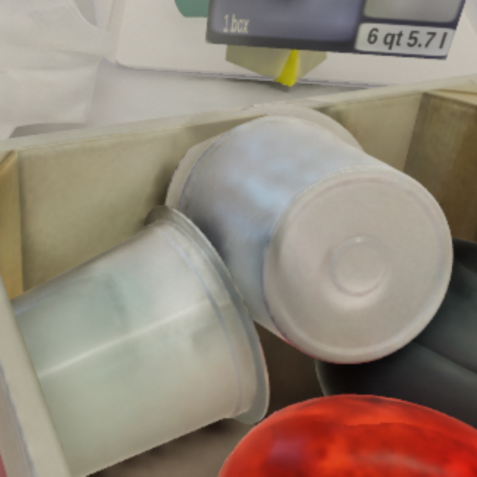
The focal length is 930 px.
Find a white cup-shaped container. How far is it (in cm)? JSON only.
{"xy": [367, 244], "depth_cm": 16.6}
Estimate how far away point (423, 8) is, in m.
0.314
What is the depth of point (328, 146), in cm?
17.8
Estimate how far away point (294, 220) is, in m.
0.162
